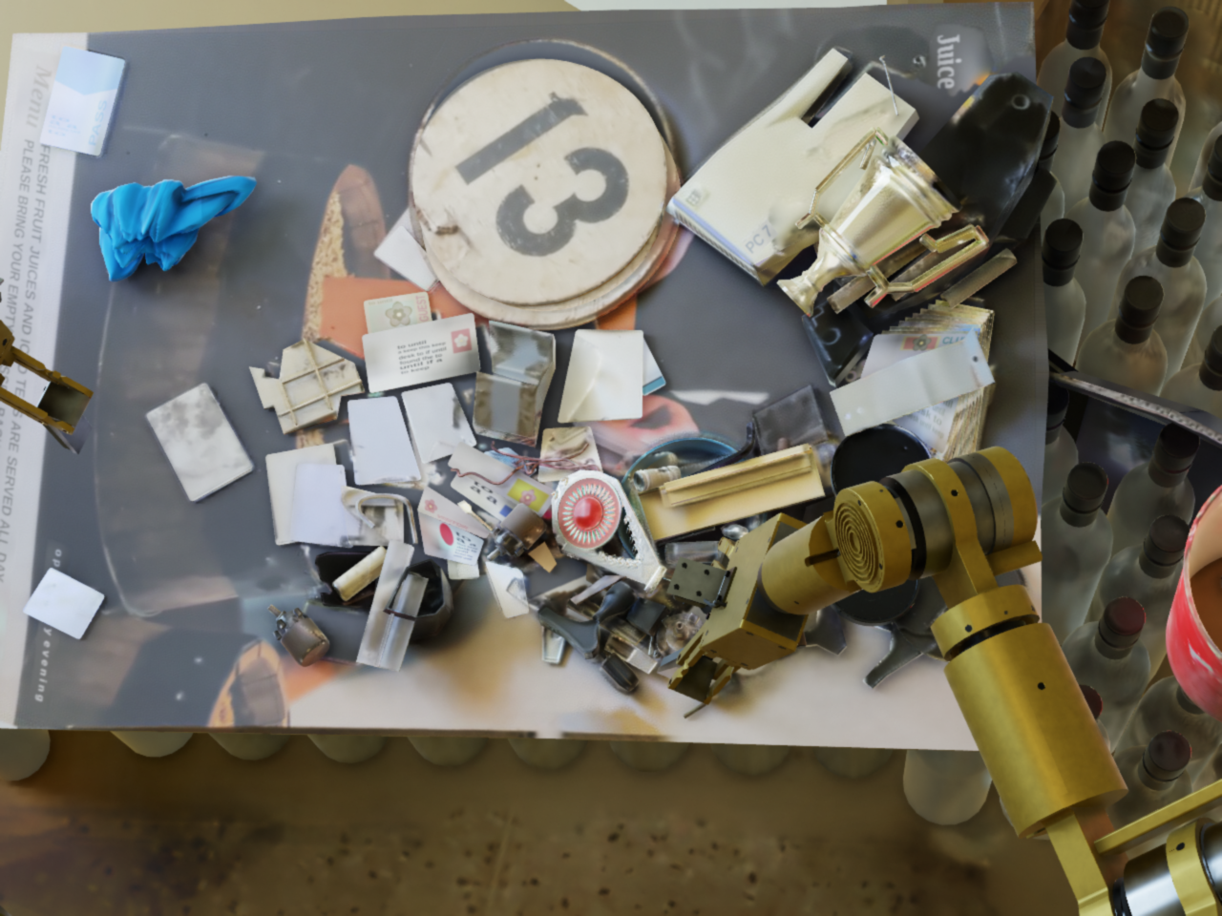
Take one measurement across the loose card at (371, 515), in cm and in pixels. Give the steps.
True size ≈ 4.6 cm
Edge pixels: (344, 515), (403, 515)
Size in the image = 403 - 344 = 59 px
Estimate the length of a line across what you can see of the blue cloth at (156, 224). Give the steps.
True size ≈ 11.4 cm
Edge pixels: (99, 237), (236, 207)
Size in the image = √((236 - 99)² + (237 - 207)²) = 140 px
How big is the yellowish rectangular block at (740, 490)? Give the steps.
True size ≈ 13.4 cm
Edge pixels: (646, 517), (818, 469)
Size in the image = √((818 - 646)² + (517 - 469)²) = 179 px
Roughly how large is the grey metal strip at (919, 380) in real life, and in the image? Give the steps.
True size ≈ 11.8 cm
Edge pixels: (837, 413), (984, 355)
Size in the image = √((984 - 837)² + (413 - 355)²) = 158 px
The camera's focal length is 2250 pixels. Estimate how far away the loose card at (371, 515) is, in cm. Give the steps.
Depth = focal length × true size / size in the image = 2250 × 4.6 / 59 = 175.4 cm
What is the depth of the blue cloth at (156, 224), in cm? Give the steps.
Depth = focal length × true size / size in the image = 2250 × 11.4 / 140 = 183.2 cm
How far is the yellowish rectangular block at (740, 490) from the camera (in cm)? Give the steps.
Depth = focal length × true size / size in the image = 2250 × 13.4 / 179 = 168.4 cm
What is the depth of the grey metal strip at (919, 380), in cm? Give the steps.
Depth = focal length × true size / size in the image = 2250 × 11.8 / 158 = 168.0 cm
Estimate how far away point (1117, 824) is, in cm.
178.4
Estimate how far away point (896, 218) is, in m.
1.661
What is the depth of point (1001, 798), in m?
1.254
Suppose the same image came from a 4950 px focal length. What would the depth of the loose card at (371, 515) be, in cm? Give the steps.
Depth = focal length × true size / size in the image = 4950 × 4.6 / 59 = 385.9 cm
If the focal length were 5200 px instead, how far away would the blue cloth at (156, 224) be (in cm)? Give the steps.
Depth = focal length × true size / size in the image = 5200 × 11.4 / 140 = 423.4 cm
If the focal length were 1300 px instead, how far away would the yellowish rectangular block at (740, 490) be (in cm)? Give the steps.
Depth = focal length × true size / size in the image = 1300 × 13.4 / 179 = 97.3 cm
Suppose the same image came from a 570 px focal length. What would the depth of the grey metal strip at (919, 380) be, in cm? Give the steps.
Depth = focal length × true size / size in the image = 570 × 11.8 / 158 = 42.6 cm
